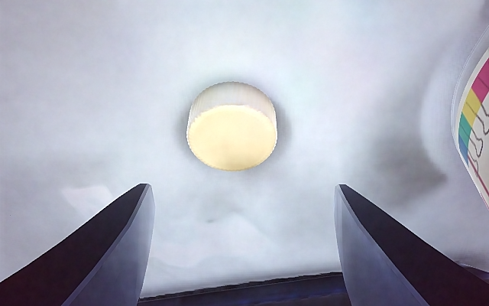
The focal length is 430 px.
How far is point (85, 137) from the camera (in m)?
0.157
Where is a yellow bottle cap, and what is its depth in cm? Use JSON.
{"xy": [216, 125], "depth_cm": 13.7}
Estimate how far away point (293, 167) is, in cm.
16.7
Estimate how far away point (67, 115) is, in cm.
15.0
